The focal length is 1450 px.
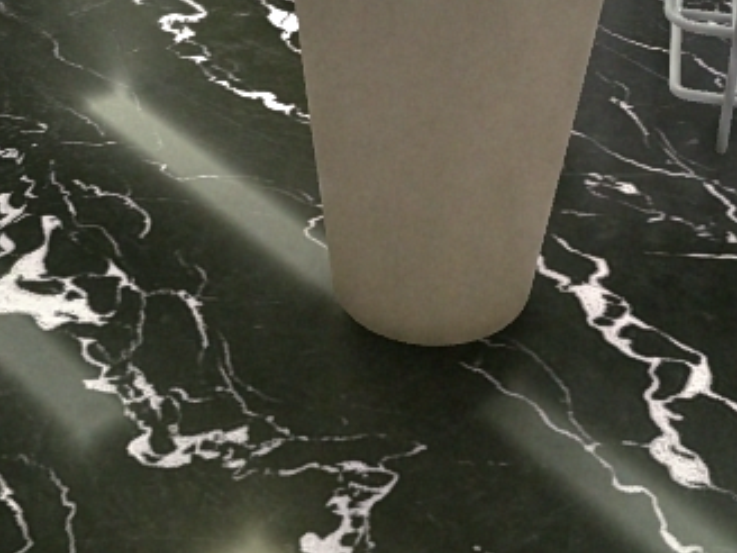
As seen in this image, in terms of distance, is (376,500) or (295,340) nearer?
(376,500)

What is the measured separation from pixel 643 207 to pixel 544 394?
10.3 cm

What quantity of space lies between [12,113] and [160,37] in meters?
0.074

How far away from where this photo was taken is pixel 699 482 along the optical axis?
1.251 ft

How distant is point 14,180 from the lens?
1.597ft

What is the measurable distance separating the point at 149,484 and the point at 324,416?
0.051m

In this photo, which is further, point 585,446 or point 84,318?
point 84,318

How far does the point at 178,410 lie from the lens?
0.401 meters

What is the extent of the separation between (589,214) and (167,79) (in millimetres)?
169

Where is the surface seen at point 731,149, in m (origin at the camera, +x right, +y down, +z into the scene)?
(0.131, -0.046, 0.513)

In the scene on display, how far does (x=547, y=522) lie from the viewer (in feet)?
1.212

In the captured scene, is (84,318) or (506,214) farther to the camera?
(84,318)

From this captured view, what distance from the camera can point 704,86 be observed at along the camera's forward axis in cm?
54.8

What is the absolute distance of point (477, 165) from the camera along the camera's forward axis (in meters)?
0.374

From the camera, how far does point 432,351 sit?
422 millimetres

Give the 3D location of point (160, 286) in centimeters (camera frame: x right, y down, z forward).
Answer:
(-6.2, 0.3, 44.4)

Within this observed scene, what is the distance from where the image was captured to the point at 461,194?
1.248 feet
